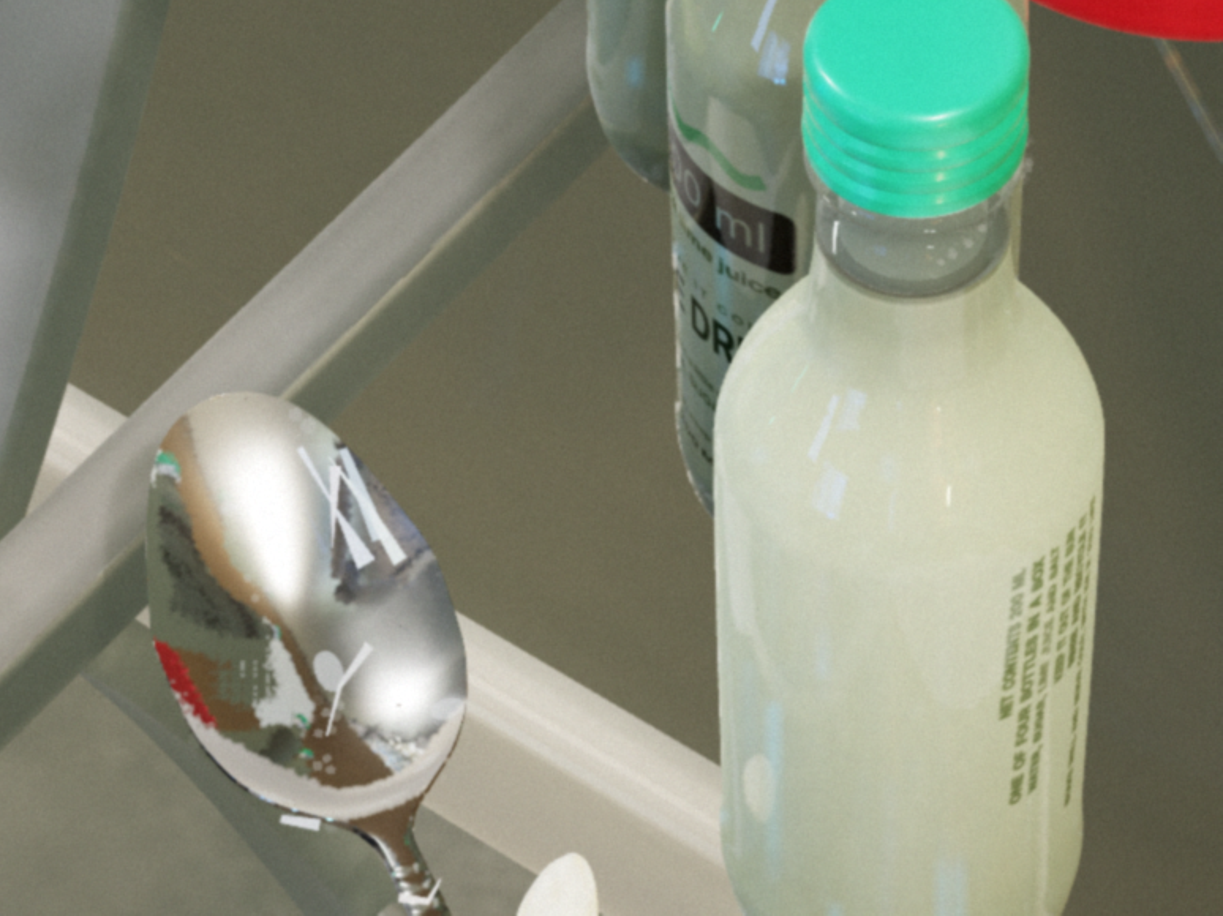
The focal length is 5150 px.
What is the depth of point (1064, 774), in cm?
66.9
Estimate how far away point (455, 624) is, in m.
0.73
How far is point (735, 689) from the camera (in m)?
0.66
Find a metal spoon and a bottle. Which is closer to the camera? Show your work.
Metal spoon: pixel (353, 705), depth ≈ 73.4 cm
Bottle: pixel (844, 484), depth ≈ 61.8 cm
Depths: 61.8 < 73.4
Closer to the camera: bottle
